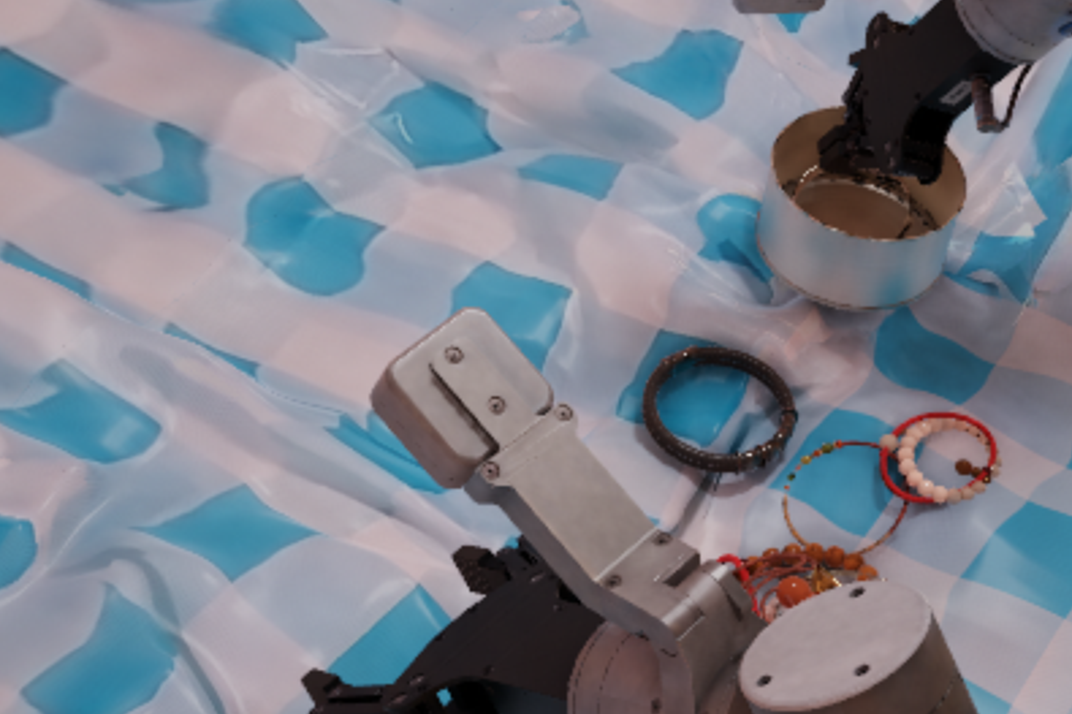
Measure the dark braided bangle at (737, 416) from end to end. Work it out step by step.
Real size ~ 7.5 cm
Endpoints: (646, 386), (791, 434)
Apparent size = sqrt((791 - 646)**2 + (434 - 386)**2) = 153 px
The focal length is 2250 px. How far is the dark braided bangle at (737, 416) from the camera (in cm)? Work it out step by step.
Depth = focal length * real size / apparent size = 2250 * 7.5 / 153 = 110.3 cm
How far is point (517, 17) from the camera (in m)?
1.277
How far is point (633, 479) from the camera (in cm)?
108.4
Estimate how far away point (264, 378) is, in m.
1.117
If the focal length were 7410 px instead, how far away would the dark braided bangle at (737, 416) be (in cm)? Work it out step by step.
Depth = focal length * real size / apparent size = 7410 * 7.5 / 153 = 363.2 cm
